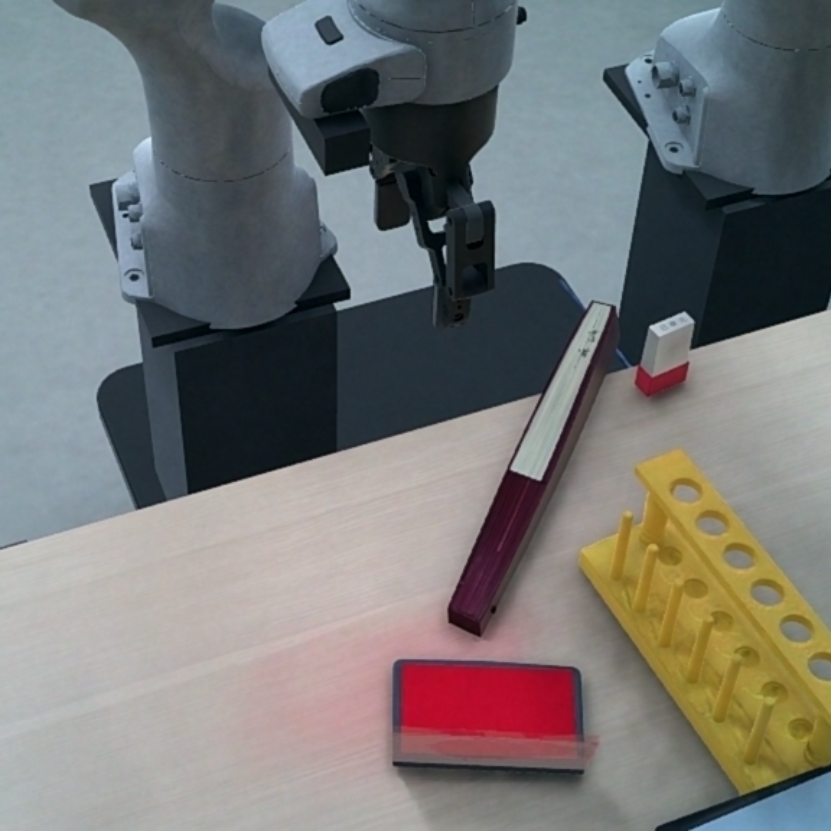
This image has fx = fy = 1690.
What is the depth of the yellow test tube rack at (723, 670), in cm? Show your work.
Real size ≈ 20.6 cm
Edge pixels: (623, 512), (828, 765)
Size in the image = √((828 − 623)² + (765 − 512)²) = 326 px
Depth = focal length × real size ÷ size in the image = 1690 × 20.6 ÷ 326 = 106.8 cm
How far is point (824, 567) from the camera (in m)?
1.207
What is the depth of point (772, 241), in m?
1.521
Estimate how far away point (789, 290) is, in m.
1.580
